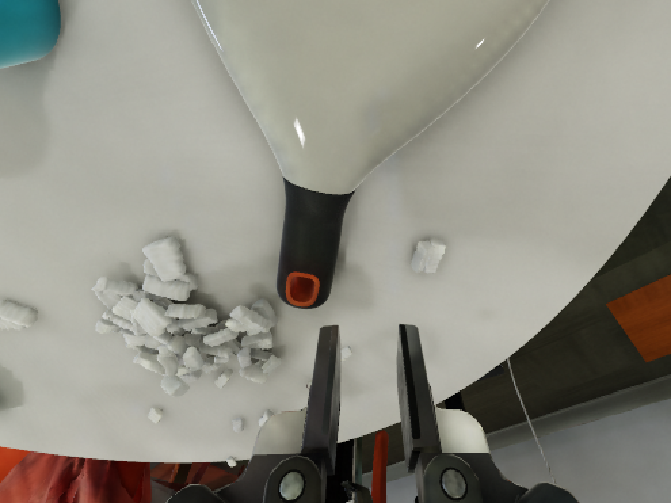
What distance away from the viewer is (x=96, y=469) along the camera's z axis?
68.8 cm

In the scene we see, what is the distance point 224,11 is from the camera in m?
0.104

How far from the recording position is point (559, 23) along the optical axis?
117mm

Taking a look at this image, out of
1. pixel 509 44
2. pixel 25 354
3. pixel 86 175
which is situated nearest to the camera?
pixel 509 44

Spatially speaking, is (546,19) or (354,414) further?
(354,414)

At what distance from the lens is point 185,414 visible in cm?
36.7

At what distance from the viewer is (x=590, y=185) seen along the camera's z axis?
15.7 centimetres

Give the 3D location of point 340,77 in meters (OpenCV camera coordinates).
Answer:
(0.003, -0.065, 0.110)

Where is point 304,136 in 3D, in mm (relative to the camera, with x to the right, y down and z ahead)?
(-12, -49, 125)

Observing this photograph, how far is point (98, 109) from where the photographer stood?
0.164 meters

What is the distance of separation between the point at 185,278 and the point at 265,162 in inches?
4.26

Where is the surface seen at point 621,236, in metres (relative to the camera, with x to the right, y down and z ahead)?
(0.191, -0.010, 0.174)

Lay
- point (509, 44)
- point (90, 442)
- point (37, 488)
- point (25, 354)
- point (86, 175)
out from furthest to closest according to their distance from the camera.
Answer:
point (37, 488) > point (90, 442) > point (25, 354) > point (86, 175) > point (509, 44)

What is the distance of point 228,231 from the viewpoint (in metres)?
0.202

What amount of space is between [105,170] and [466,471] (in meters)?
0.222

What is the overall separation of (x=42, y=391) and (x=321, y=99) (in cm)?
43.7

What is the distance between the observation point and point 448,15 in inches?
3.77

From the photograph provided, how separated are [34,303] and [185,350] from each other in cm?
12.7

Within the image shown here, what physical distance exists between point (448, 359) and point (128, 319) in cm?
27.2

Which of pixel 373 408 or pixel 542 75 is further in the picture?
pixel 373 408

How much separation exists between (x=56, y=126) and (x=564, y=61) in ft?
0.847

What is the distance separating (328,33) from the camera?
0.102 meters

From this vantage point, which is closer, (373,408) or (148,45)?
(148,45)
